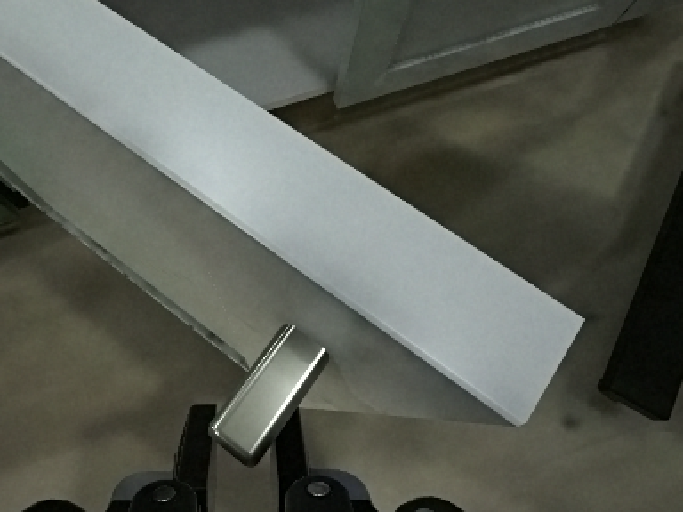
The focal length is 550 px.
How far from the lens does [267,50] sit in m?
0.727

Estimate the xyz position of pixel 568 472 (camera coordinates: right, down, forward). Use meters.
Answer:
(0.277, 0.268, 0.761)

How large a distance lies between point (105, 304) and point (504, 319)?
0.740 meters

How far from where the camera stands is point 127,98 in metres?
0.081

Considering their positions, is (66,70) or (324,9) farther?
(324,9)

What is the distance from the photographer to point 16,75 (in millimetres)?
82

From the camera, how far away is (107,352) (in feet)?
2.337

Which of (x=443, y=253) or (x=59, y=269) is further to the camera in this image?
(x=59, y=269)

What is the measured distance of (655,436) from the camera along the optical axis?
789mm

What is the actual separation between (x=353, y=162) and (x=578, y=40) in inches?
17.12

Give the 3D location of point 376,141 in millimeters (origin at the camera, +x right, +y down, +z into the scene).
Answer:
(49, -178, 848)

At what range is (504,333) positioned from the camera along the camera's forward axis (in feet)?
0.259

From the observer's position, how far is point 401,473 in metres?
0.730

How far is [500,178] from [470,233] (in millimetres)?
102

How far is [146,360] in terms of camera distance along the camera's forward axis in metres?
0.718

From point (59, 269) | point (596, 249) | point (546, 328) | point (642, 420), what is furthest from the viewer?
point (596, 249)

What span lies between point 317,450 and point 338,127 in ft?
1.533
